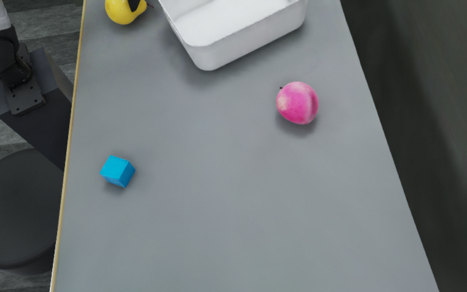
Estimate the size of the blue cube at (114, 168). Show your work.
Actual size: about 5.5 cm
Endpoints: (104, 163), (131, 178)
Apparent size = sqrt((131 - 104)^2 + (178 - 163)^2) = 31 px
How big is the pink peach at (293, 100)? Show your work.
Actual size: about 7.6 cm
Endpoints: (277, 95), (317, 109)
Apparent size = sqrt((317 - 277)^2 + (109 - 95)^2) = 42 px
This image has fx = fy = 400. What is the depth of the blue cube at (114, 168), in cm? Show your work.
Distance = focal length * actual size / apparent size = 400 * 5.5 / 31 = 71.0 cm
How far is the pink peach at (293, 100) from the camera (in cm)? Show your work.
Distance = focal length * actual size / apparent size = 400 * 7.6 / 42 = 72.4 cm
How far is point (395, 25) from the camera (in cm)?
103.2
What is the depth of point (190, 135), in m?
0.775
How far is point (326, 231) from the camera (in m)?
0.656
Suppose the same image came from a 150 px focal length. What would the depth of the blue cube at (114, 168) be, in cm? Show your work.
Distance = focal length * actual size / apparent size = 150 * 5.5 / 31 = 26.6 cm
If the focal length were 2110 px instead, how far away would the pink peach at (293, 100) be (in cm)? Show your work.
Distance = focal length * actual size / apparent size = 2110 * 7.6 / 42 = 381.8 cm
